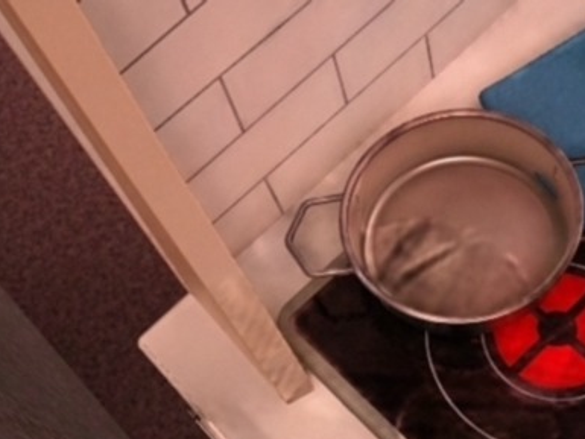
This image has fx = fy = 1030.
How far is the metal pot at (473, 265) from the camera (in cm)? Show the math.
Actual span ≈ 9.8 cm
Opposite edges: (392, 129), (537, 308)
Span in pixels = √((537 − 392)² + (308 − 129)²) = 230 px
Depth = focal length × actual span ÷ span in pixels = 1030 × 9.8 ÷ 230 = 43.9 cm
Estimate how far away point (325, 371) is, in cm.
43.8
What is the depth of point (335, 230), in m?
0.470
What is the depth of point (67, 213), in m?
1.291
